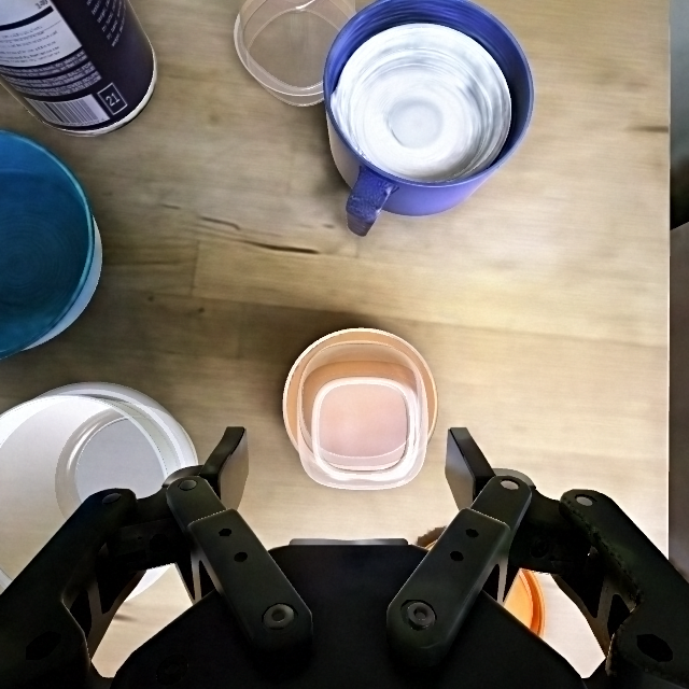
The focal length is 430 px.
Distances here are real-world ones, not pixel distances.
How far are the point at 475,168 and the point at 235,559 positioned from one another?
0.703 feet

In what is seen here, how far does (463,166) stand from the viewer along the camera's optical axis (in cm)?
24.7

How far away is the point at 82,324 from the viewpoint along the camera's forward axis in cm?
24.4

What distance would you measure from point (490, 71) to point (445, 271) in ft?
0.361

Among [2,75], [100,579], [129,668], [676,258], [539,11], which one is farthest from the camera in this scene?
[676,258]

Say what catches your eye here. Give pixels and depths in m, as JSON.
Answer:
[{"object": "clear plastic container", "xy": [338, 392], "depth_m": 0.162}]

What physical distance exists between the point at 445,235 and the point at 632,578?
20.4 cm

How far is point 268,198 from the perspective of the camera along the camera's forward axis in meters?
0.258

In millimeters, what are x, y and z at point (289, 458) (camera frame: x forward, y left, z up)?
(241, 31, -63)

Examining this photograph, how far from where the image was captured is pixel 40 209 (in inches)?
9.67

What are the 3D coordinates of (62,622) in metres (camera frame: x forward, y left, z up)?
(0.081, 0.053, -0.052)

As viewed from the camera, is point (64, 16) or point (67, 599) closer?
point (67, 599)

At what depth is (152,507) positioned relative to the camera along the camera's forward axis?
122 millimetres

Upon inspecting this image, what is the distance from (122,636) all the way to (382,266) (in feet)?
0.800

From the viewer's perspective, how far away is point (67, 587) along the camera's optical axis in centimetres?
9.1

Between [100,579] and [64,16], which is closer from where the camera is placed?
[100,579]

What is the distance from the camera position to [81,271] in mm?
243

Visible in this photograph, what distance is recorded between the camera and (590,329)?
0.846 feet
